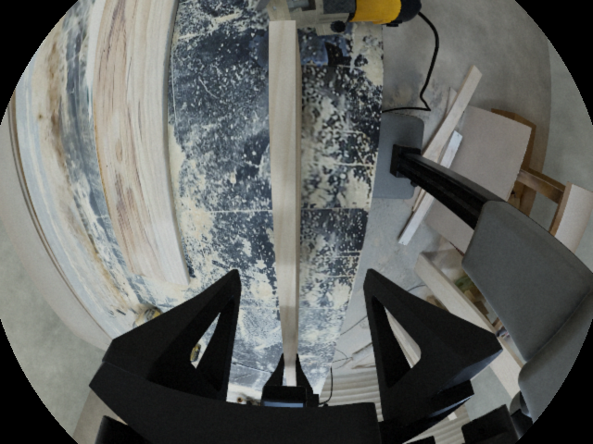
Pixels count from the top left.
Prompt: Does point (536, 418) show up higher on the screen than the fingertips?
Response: no

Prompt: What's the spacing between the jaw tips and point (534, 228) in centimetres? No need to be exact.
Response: roughly 40 centimeters

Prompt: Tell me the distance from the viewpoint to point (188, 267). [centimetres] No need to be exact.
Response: roughly 43 centimeters

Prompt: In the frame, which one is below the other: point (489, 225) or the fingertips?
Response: the fingertips

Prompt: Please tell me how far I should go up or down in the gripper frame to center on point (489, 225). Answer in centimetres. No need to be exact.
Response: down: 6 centimeters

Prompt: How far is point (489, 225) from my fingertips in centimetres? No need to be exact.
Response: roughly 40 centimeters

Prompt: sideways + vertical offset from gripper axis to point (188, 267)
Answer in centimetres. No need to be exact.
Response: left: 24 centimeters, down: 21 centimeters

